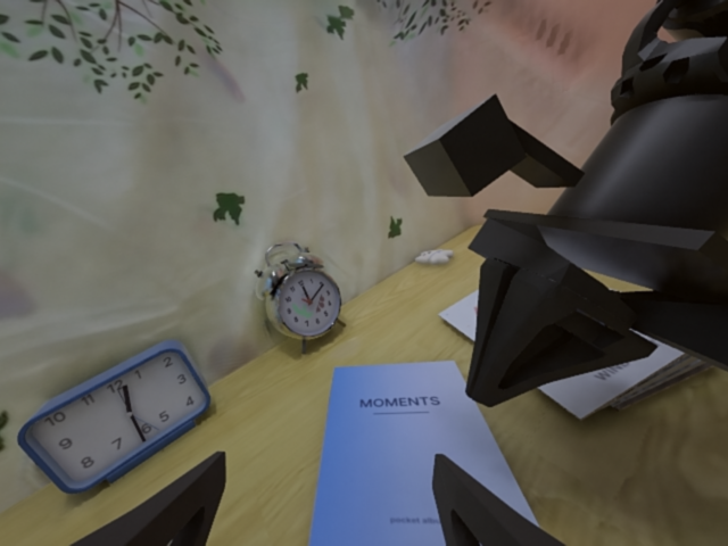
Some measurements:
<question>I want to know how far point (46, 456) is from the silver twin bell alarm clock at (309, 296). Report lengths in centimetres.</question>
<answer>31.0 centimetres</answer>
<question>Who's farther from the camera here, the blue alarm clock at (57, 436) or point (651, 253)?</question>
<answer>The blue alarm clock at (57, 436)</answer>
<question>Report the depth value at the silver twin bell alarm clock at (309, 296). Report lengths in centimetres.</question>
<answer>37.3 centimetres</answer>
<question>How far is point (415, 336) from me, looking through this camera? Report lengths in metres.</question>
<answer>0.343 metres</answer>
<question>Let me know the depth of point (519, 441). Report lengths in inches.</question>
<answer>7.8 inches</answer>
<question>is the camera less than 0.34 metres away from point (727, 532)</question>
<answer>Yep</answer>
